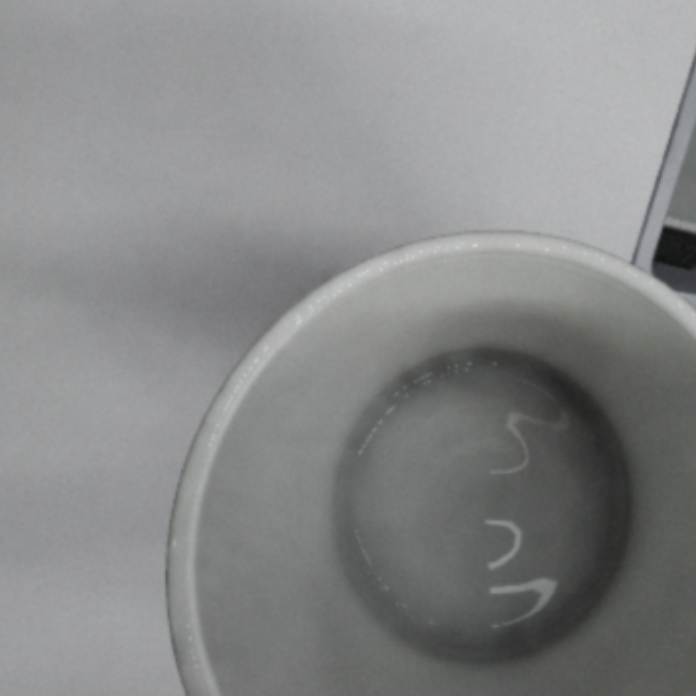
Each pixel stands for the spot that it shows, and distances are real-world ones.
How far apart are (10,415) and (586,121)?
0.690 ft

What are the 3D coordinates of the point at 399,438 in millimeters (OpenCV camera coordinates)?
(16, 22, 180)

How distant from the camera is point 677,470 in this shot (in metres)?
0.12

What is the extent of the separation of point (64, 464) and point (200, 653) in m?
0.18

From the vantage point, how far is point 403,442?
0.18 metres

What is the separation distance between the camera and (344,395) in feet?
0.49

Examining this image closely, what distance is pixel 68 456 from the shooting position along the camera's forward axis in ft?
0.83

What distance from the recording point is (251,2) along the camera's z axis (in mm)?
186

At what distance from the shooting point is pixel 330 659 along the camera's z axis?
0.13 meters

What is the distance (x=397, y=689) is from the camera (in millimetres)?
137

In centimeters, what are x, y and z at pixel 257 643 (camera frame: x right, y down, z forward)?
(-1.1, 4.2, 10.9)

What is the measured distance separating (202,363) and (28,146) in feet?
0.27

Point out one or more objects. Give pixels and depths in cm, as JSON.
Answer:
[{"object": "mug", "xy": [535, 643], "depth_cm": 16.3}]

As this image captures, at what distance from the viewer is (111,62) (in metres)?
0.19
